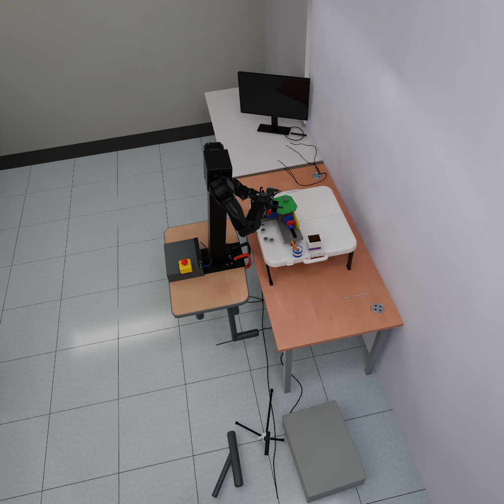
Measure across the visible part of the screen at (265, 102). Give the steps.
Actual span ≈ 54.1 cm
Opposite edges: (239, 100), (309, 107)
Span in the image = √((309 - 239)² + (107 - 100)²) = 70 px
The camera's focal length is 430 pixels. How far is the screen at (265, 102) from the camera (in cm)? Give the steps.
Distance from the camera = focal length × actual span / span in the image = 430 × 54.1 / 70 = 332.3 cm
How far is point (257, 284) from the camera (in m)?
3.394
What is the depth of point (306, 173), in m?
3.105
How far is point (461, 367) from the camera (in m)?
1.796
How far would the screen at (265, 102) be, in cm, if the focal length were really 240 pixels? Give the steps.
Distance from the camera = focal length × actual span / span in the image = 240 × 54.1 / 70 = 185.5 cm
